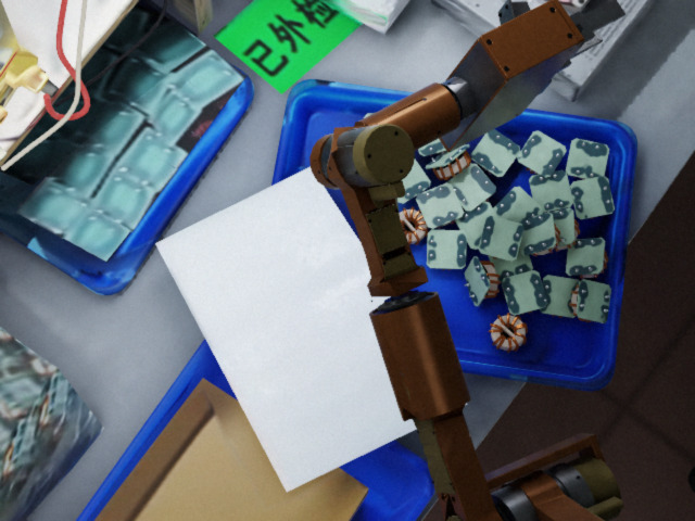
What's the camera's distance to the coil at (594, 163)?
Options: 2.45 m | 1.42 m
2.45 m
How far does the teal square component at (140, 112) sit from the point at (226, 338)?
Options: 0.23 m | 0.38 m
0.23 m
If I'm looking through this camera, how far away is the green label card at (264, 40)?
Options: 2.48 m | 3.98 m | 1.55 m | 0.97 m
2.48 m
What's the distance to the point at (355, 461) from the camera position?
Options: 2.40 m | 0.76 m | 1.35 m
2.40 m
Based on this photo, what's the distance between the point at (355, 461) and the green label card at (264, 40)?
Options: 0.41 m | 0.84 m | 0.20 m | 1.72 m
0.41 m
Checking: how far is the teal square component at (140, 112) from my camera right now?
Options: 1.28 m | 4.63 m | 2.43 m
2.43 m
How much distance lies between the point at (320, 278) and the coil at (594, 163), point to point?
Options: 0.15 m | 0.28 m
0.28 m
